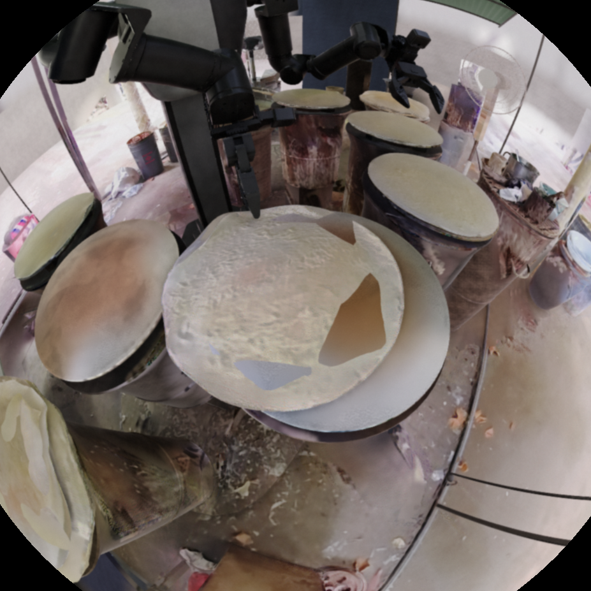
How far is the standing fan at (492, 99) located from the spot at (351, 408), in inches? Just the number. 77
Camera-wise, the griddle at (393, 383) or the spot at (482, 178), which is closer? griddle at (393, 383)
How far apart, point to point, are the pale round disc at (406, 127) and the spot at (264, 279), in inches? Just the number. 35
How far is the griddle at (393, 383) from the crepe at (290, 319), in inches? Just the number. 7
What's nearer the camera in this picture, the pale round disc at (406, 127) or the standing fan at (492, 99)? pale round disc
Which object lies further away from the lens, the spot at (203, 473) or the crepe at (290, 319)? spot at (203, 473)
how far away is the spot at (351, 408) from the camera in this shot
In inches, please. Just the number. 11
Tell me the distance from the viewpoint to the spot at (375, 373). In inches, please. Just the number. 12
